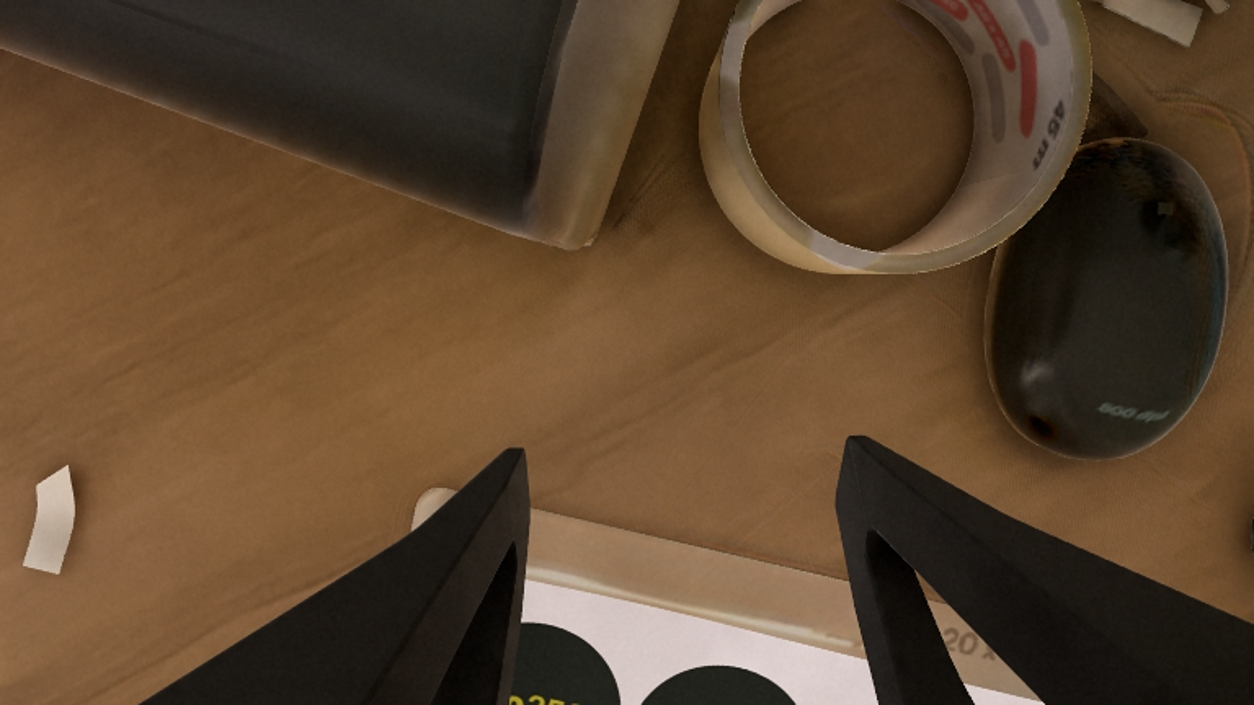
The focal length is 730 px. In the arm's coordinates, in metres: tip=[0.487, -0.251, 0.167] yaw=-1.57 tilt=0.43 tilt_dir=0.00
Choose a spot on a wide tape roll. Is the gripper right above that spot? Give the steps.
Wide tape roll: pixel (1024, 72)
Going straight down, the gripper lands at: (654, 374)
Error right in the image: about 0.097 m
Error up in the image: about 0.085 m
Image right, in the arm's axes = (cos(yaw), sin(yaw)) = (cos(-1.57), sin(-1.57)) = (0.001, -1.000)
Image up, in the arm's axes = (-sin(yaw), cos(yaw)) = (1.000, 0.001)
Move = error right * image right + error up * image up = 0.097 * (0.001, -1.000) + 0.085 * (1.000, 0.001) = (0.085, -0.097) m
Goal = tip + move = (0.487, -0.251) + (0.085, -0.097) = (0.572, -0.348) m
Distance to move = sqrt(0.085^2 + (-0.097)^2) = 0.129 m
Lined up (within 0.02 m)? 0.129 >= 0.02, so no
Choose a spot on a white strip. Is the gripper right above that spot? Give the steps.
White strip: pixel (46, 529)
Going straight down, the gripper lands at: (654, 374)
Error right in the image: about -0.196 m
Error up in the image: about -0.050 m
Image right, in the arm's axes = (cos(yaw), sin(yaw)) = (cos(-1.57), sin(-1.57)) = (0.001, -1.000)
Image up, in the arm's axes = (-sin(yaw), cos(yaw)) = (1.000, 0.001)
Move = error right * image right + error up * image up = -0.196 * (0.001, -1.000) + (-0.050) * (1.000, 0.001) = (-0.050, 0.196) m
Goal = tip + move = (0.487, -0.251) + (-0.050, 0.196) = (0.437, -0.055) m
Distance to move = sqrt((-0.050)^2 + 0.196^2) = 0.202 m
Lined up (within 0.02 m)? 0.202 >= 0.02, so no
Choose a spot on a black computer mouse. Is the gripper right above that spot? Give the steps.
Black computer mouse: pixel (1109, 255)
Going straight down, the gripper lands at: (654, 374)
Error right in the image: about 0.123 m
Error up in the image: about 0.037 m
Image right, in the arm's axes = (cos(yaw), sin(yaw)) = (cos(-1.57), sin(-1.57)) = (0.001, -1.000)
Image up, in the arm's axes = (-sin(yaw), cos(yaw)) = (1.000, 0.001)
Move = error right * image right + error up * image up = 0.123 * (0.001, -1.000) + 0.037 * (1.000, 0.001) = (0.037, -0.123) m
Goal = tip + move = (0.487, -0.251) + (0.037, -0.123) = (0.524, -0.374) m
Distance to move = sqrt(0.037^2 + (-0.123)^2) = 0.128 m
Lined up (within 0.02 m)? 0.128 >= 0.02, so no
